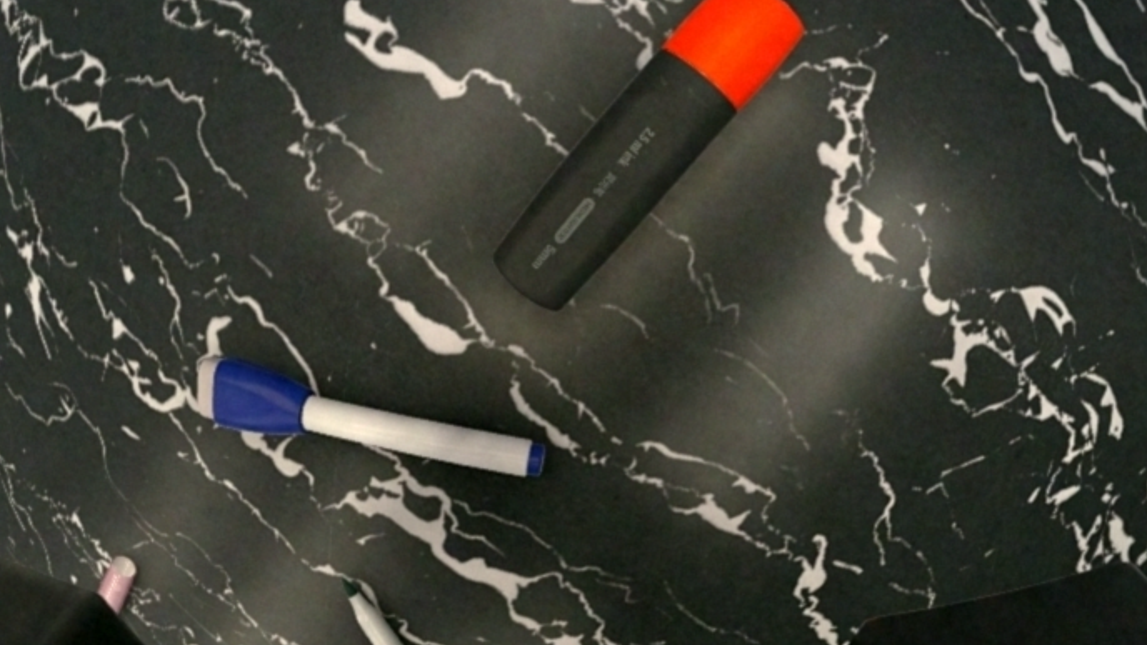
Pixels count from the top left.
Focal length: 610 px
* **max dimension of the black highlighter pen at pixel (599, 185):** 7 cm
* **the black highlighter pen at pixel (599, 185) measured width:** 3 cm
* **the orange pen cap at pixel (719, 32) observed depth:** 14 cm
